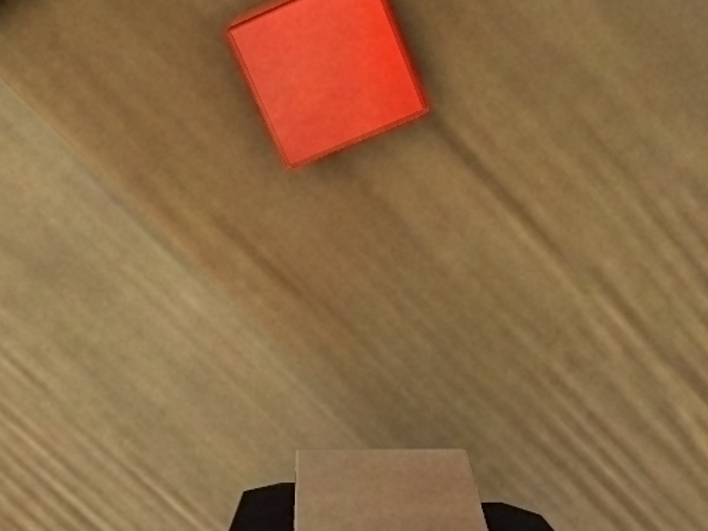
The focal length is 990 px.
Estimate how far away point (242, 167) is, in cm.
21.5
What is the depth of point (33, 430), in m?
0.238
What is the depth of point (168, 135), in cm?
21.3
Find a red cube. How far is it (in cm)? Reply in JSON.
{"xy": [318, 34], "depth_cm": 17.8}
